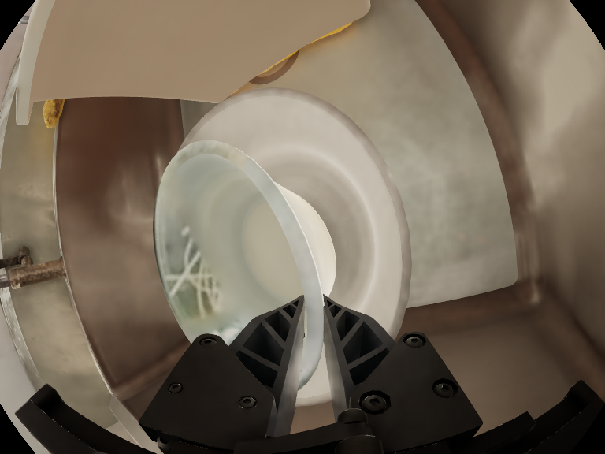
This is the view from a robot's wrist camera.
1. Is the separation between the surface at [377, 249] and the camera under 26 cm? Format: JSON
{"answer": true}
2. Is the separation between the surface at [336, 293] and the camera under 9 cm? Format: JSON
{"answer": false}
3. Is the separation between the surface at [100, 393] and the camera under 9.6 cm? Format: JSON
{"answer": false}
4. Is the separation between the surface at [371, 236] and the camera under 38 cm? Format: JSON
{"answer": true}
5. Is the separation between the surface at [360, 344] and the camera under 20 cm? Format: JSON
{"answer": true}
